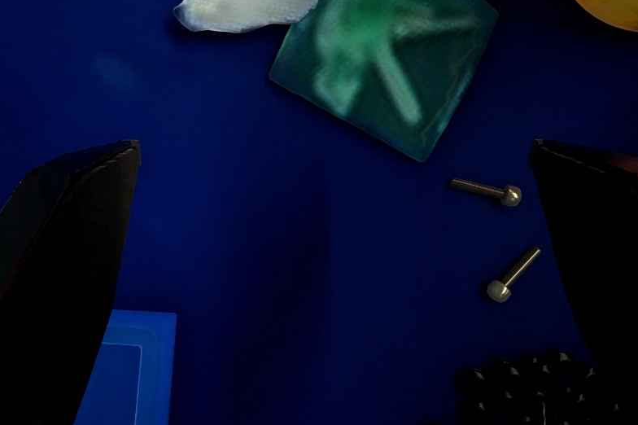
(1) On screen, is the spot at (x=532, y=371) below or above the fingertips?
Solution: below
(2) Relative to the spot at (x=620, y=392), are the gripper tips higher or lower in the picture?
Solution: higher
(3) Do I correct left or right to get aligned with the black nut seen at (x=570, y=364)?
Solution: right
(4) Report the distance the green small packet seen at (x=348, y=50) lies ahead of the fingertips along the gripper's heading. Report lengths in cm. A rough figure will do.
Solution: 7
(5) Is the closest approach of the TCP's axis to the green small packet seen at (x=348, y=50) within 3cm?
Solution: yes
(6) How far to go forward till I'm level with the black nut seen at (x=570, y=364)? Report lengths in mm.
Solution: 17
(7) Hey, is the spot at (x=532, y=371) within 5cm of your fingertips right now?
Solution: no
